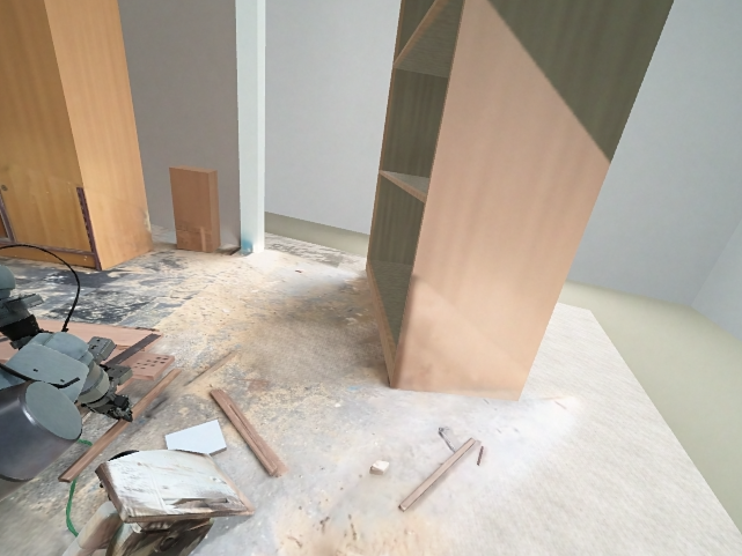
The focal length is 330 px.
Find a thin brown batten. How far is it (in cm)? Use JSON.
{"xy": [261, 453], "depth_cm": 92.3}
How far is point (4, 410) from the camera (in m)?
0.33
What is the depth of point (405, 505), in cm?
85.2
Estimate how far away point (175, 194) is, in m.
2.19
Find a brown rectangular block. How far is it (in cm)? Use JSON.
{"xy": [197, 223], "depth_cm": 228.3}
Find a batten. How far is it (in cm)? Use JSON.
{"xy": [460, 453], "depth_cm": 103.1}
